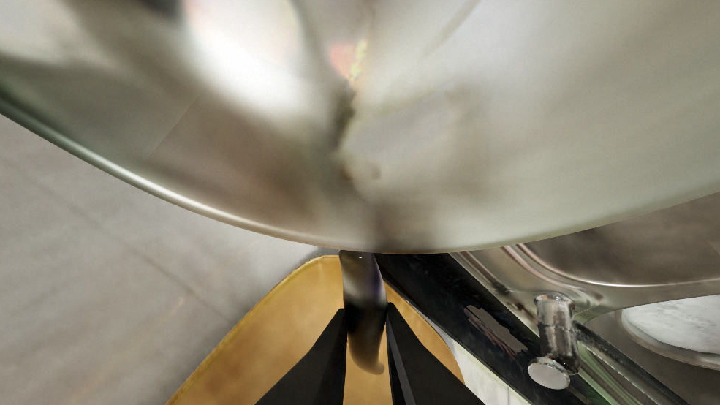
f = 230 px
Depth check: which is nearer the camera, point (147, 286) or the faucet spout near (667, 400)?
Point (147, 286)

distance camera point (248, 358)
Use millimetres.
192 millimetres

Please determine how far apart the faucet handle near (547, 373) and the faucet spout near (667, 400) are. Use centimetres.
10.4 centimetres

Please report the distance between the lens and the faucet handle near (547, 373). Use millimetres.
265 millimetres

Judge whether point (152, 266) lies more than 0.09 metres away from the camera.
Yes

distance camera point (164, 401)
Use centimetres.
18.1 centimetres

